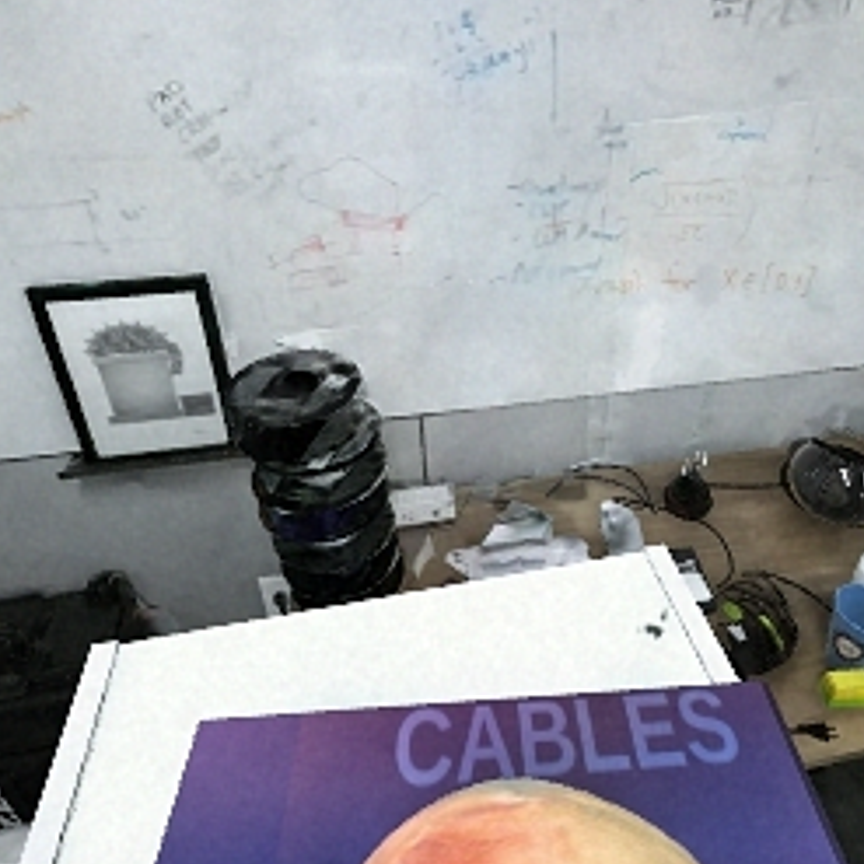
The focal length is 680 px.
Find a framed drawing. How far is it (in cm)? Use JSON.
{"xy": [169, 386], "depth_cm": 115.4}
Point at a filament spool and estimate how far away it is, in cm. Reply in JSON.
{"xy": [306, 390], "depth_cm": 106.6}
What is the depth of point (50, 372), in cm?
113.0
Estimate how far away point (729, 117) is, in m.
1.115
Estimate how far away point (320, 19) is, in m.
0.936
